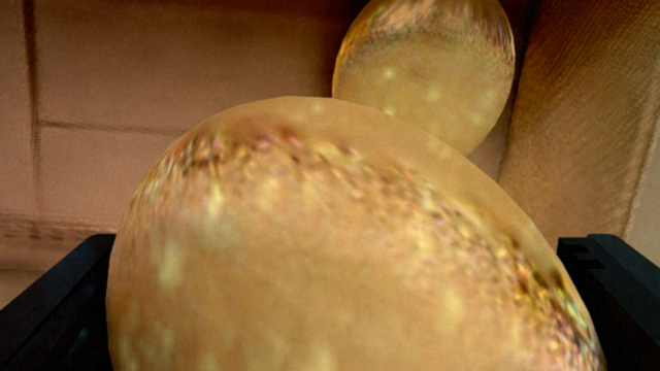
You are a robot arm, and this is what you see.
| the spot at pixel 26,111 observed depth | 17 centimetres |
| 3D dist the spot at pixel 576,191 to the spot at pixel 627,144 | 2 centimetres |
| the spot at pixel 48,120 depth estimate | 17 centimetres |
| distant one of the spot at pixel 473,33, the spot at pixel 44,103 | the spot at pixel 44,103 |
